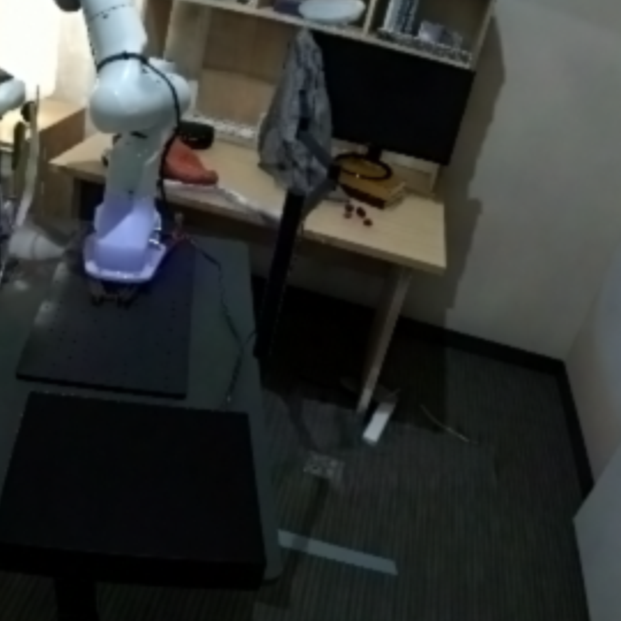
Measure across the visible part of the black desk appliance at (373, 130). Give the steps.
True size ≈ 43.0 cm
Endpoints: (361, 179), (394, 48)
Apparent size = sqrt((394 - 361)^2 + (179 - 48)^2) = 135 px
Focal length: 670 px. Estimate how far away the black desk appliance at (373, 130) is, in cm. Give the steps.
Distance = focal length * true size / apparent size = 670 * 43.0 / 135 = 213.4 cm
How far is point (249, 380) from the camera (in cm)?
120.4
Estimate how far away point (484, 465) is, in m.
2.33
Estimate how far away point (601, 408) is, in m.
2.39
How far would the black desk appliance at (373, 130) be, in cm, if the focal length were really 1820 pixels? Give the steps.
Distance = focal length * true size / apparent size = 1820 * 43.0 / 135 = 579.7 cm
